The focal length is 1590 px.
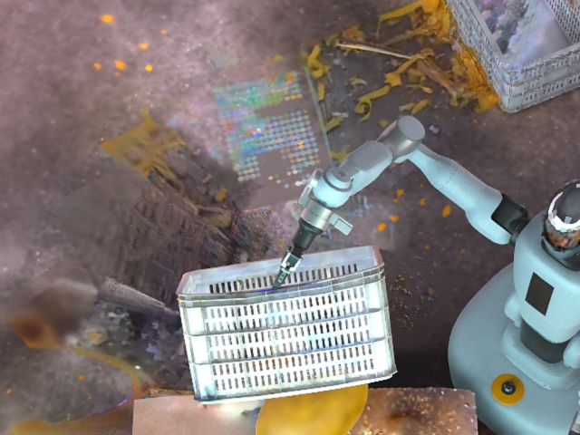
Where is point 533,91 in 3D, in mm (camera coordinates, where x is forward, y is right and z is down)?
(5255, 802, -417)

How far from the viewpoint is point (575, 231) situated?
3.882 meters

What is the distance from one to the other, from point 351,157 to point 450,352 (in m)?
0.979

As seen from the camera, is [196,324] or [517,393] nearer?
[196,324]

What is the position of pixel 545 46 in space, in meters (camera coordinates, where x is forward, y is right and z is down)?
(5.434, 0.870, -0.582)

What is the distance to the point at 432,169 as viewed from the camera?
4.218 m

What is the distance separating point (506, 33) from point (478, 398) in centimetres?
142.9

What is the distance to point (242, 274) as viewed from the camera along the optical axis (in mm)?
4300

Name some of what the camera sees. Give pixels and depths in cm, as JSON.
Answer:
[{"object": "plastic basket", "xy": [374, 348], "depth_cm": 400.0}]

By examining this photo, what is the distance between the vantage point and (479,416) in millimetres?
4748

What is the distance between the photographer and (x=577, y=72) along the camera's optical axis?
527.6 cm

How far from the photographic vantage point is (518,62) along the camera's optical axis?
17.757 ft

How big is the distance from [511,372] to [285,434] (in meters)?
0.727

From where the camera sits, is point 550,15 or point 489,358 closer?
point 489,358

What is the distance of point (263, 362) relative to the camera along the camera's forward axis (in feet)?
13.117

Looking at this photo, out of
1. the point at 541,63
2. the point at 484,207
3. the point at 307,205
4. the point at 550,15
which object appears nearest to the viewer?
the point at 307,205

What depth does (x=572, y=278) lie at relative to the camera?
4.084 m

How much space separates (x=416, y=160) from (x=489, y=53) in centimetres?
112.7
